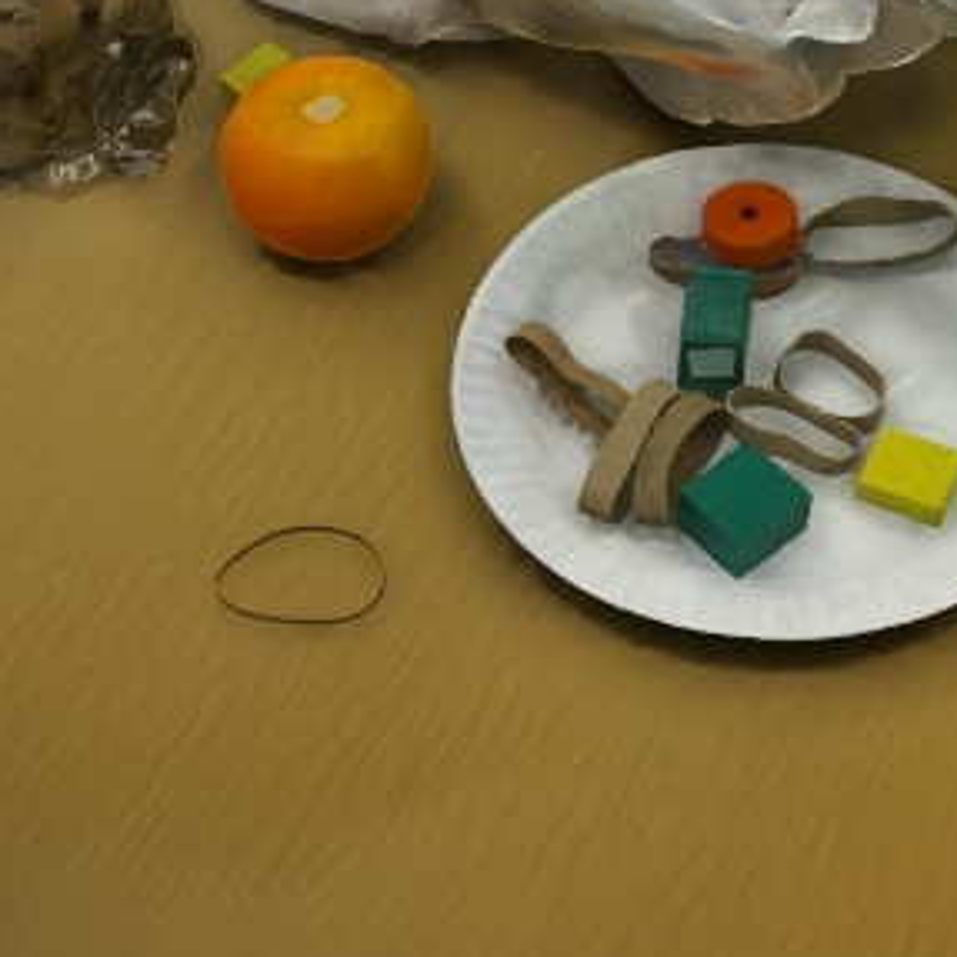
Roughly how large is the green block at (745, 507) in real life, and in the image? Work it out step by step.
Physical span ~ 3.9 cm
Edges: (703, 550), (783, 470)
Span in the image = sqrt((783 - 703)**2 + (550 - 470)**2) = 113 px
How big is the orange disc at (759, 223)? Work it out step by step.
Physical span ~ 3.6 cm
Edges: (700, 223), (799, 223)
Span in the image = 799 - 700 = 99 px
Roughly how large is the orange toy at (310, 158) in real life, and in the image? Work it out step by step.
Physical span ~ 7.6 cm
Edges: (220, 158), (432, 158)
Span in the image = 432 - 220 = 212 px
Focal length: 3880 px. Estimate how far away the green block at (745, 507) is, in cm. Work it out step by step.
Depth = focal length * physical span / span in the image = 3880 * 3.9 / 113 = 133.9 cm
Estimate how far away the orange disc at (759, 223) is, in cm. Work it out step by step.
Depth = focal length * physical span / span in the image = 3880 * 3.6 / 99 = 141.1 cm
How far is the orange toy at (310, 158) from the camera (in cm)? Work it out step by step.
Depth = focal length * physical span / span in the image = 3880 * 7.6 / 212 = 139.1 cm
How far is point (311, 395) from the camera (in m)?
1.39
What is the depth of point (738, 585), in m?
1.34
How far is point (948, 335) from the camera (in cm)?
142.4
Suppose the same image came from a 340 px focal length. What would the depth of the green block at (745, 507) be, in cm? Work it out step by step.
Depth = focal length * physical span / span in the image = 340 * 3.9 / 113 = 11.7 cm
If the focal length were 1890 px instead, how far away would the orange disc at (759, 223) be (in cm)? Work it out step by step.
Depth = focal length * physical span / span in the image = 1890 * 3.6 / 99 = 68.7 cm
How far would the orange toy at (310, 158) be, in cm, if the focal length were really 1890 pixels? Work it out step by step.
Depth = focal length * physical span / span in the image = 1890 * 7.6 / 212 = 67.8 cm
